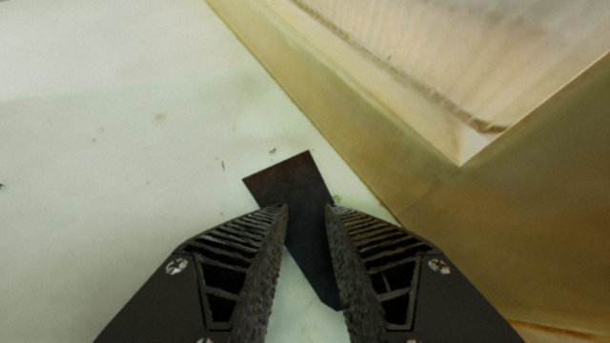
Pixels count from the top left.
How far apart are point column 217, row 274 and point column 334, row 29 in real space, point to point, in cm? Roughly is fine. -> 13
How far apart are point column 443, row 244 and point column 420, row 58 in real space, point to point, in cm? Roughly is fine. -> 8
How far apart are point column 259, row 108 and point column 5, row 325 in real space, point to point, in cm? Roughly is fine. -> 17
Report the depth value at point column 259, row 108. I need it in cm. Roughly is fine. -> 15
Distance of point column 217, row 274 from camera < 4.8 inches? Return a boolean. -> true
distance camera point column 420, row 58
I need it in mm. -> 76
